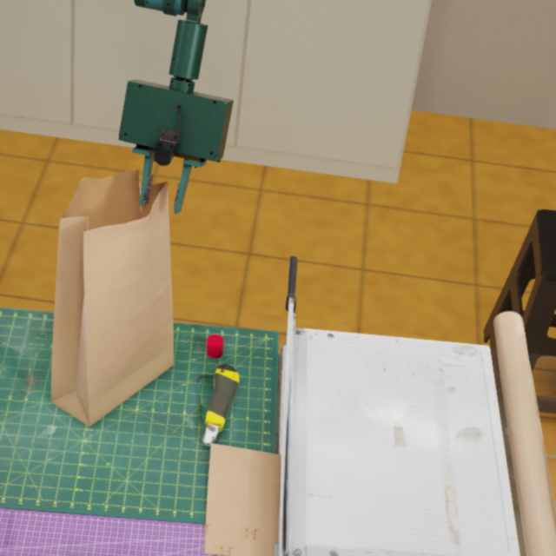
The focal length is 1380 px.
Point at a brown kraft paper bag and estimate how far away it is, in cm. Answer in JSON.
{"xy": [99, 247], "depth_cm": 198.0}
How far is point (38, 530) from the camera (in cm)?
198.9
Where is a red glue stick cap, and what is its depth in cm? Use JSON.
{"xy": [217, 350], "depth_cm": 230.4}
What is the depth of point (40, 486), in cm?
205.5
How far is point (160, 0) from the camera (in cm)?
194.9
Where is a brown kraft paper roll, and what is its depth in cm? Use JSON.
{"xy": [528, 481], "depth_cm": 210.8}
